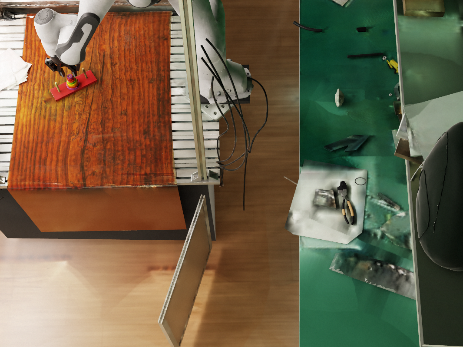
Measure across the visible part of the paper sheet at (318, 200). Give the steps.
Actual span ≈ 25.8 cm
Edge pixels: (293, 196), (364, 208)
Span in pixels = sqrt((364 - 293)^2 + (208 - 196)^2) = 72 px
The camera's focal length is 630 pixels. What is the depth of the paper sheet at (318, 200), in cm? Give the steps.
Distance = focal length * actual span / span in pixels = 630 * 25.8 / 72 = 225.8 cm
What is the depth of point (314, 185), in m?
2.332
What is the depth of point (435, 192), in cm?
175.4
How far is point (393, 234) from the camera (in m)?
2.247
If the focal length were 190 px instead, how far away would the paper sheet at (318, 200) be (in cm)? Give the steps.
Distance = focal length * actual span / span in pixels = 190 * 25.8 / 72 = 68.1 cm
